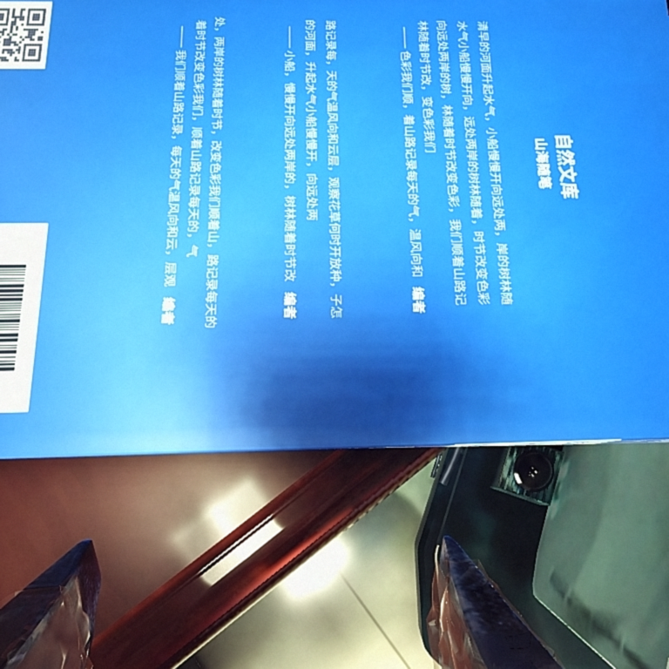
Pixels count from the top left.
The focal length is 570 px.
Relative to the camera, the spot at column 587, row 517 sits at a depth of 623 mm.
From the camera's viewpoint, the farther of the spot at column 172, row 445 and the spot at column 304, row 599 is the spot at column 304, row 599.
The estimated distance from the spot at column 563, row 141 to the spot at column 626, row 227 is 30 mm.
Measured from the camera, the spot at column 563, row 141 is 160 mm away.
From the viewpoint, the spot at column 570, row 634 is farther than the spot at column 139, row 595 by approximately 575 mm.
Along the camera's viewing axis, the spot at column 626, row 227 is 154 mm out.
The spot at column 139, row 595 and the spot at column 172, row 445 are 42 mm apart.
